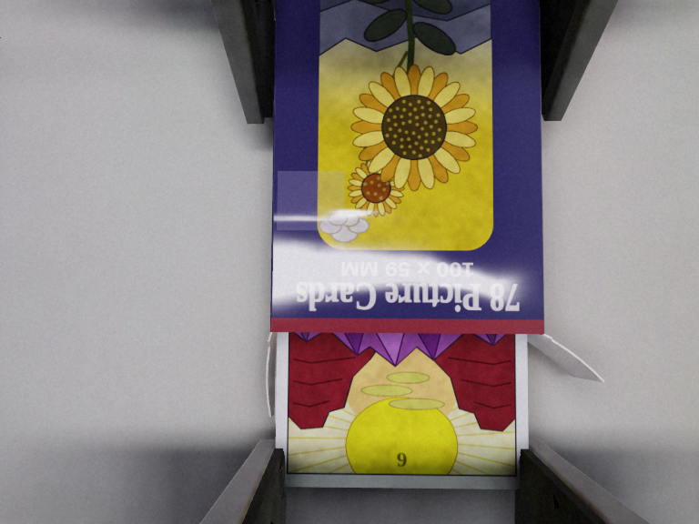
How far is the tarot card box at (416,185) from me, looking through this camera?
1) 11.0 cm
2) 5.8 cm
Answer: 1
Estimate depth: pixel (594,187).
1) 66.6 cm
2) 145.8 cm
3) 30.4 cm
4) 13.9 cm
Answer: 4
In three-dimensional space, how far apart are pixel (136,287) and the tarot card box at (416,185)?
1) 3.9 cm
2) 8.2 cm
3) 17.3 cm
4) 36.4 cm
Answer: 2
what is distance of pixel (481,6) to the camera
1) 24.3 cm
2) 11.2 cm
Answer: 2
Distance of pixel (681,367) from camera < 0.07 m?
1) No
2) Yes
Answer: 1
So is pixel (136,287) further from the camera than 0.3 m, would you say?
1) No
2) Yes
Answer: 1
